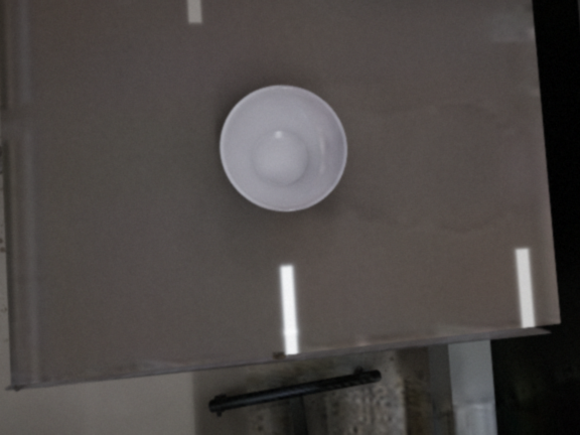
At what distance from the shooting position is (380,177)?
21.07 inches

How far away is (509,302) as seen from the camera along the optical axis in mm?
545

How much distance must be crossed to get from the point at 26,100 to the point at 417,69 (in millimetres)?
444

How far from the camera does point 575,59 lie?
2.279ft

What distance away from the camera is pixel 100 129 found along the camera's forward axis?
1.654ft

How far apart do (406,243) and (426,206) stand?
2.02 inches

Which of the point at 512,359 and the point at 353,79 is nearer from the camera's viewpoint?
the point at 353,79

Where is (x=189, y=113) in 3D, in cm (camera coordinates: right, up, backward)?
(-11.3, 11.8, -51.5)

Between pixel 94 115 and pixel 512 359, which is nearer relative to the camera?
pixel 94 115

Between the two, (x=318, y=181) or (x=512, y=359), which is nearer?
(x=318, y=181)

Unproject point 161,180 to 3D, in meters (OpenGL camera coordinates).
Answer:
(-0.142, 0.041, -0.508)

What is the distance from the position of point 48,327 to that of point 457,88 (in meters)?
0.543

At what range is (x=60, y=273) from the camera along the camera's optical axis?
19.39 inches

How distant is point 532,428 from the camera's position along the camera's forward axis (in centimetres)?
86.1

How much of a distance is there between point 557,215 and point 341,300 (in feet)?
1.563

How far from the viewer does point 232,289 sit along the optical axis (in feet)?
1.675

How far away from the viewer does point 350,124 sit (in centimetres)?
53.5
